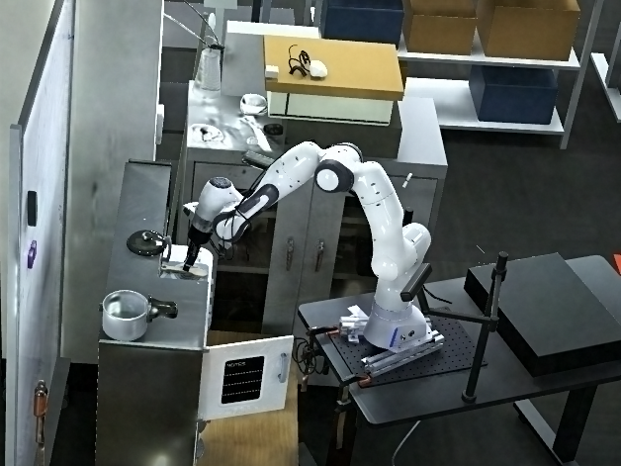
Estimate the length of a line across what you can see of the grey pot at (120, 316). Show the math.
True size ≈ 20.6 cm
Edges: (102, 320), (176, 305)
Size in the image = √((176 − 102)² + (320 − 305)²) = 76 px
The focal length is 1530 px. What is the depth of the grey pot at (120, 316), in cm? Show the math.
Distance from the camera = focal length × true size / size in the image = 1530 × 20.6 / 76 = 414.7 cm
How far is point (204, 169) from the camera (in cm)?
535.3
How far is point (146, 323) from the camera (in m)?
4.226
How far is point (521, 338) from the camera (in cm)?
496.5
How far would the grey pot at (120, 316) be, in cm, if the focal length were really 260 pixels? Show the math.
Distance from the camera = focal length × true size / size in the image = 260 × 20.6 / 76 = 70.5 cm
